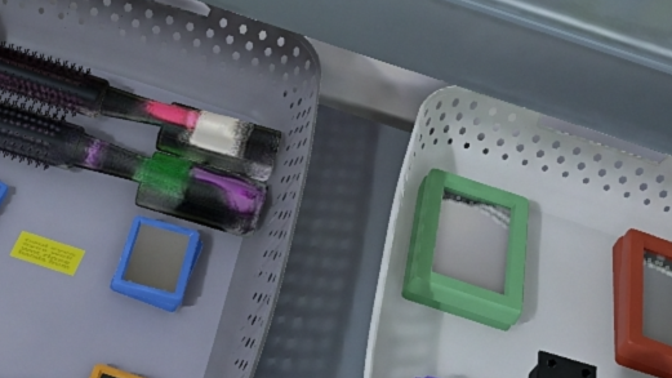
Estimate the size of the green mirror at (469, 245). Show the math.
Physical size ≈ 7.3 cm
Edges: (416, 237), (525, 255)
Size in the image = sqrt((525 - 416)^2 + (255 - 237)^2) = 110 px
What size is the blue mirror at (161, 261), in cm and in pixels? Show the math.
Physical size ≈ 4.2 cm
Edges: (122, 251), (190, 269)
Size in the image = sqrt((190 - 122)^2 + (269 - 251)^2) = 70 px
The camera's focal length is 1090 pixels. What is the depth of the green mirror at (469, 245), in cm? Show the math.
Distance from the camera = focal length * physical size / size in the image = 1090 * 7.3 / 110 = 72.3 cm
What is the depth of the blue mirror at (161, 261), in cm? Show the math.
Distance from the camera = focal length * physical size / size in the image = 1090 * 4.2 / 70 = 65.4 cm
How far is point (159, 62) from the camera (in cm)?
77.2
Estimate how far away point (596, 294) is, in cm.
72.8
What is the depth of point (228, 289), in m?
0.66
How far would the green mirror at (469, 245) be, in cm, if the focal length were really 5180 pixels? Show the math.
Distance from the camera = focal length * physical size / size in the image = 5180 * 7.3 / 110 = 343.8 cm
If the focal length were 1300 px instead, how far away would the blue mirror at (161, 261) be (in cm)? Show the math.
Distance from the camera = focal length * physical size / size in the image = 1300 * 4.2 / 70 = 78.0 cm
